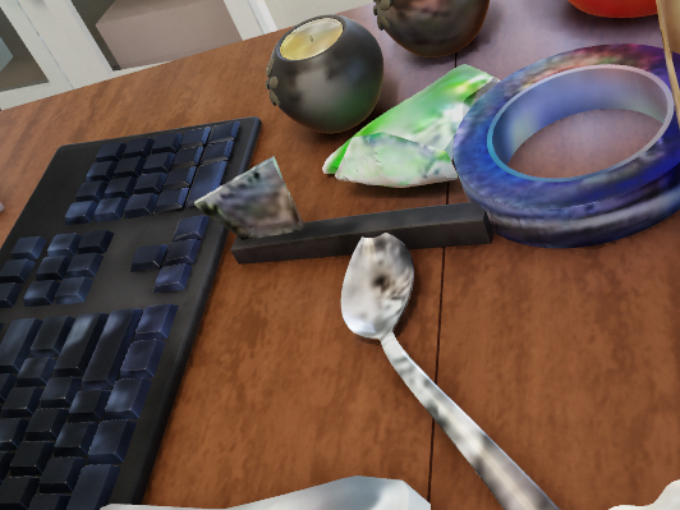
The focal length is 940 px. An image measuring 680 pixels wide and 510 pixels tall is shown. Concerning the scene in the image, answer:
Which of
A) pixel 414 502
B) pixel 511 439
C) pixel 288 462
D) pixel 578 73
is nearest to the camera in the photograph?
pixel 414 502

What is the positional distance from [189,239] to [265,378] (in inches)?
4.24

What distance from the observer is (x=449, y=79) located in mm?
501

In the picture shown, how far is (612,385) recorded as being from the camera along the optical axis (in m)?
0.347

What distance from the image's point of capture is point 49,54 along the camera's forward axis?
224.2 centimetres

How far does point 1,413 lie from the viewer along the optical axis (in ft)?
1.422

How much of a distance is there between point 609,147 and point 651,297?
0.322 feet

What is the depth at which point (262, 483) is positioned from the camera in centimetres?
37.2

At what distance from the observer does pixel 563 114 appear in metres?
0.469

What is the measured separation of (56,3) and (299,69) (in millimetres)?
1799

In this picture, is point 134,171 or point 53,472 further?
point 134,171

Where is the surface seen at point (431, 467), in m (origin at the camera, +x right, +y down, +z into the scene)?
(0.034, 0.079, 0.349)

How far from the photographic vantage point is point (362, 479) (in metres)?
0.333

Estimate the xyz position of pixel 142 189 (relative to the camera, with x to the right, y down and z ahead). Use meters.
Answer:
(-0.114, -0.038, 0.540)

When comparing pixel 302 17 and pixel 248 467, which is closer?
pixel 248 467

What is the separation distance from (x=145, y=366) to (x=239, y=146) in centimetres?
17.3

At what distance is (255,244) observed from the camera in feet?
1.536

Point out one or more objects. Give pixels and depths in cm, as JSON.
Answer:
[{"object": "metal spoon", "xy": [389, 280], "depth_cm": 42.5}, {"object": "small thin square", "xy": [256, 197], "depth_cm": 45.1}, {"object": "blue tape roll", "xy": [566, 220], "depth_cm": 39.3}]
